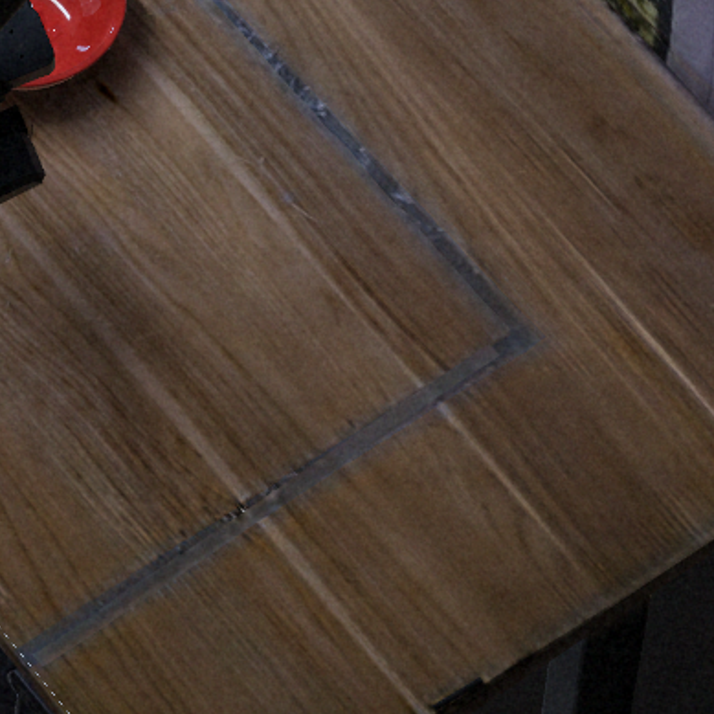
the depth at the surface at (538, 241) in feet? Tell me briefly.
I'd say 13.9 feet.

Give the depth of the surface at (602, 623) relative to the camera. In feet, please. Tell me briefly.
About 13.4 feet.

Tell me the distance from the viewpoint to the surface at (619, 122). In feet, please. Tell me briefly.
About 14.1 feet from the camera.

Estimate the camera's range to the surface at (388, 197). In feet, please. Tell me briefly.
The camera is 14.0 feet from the surface at (388, 197).

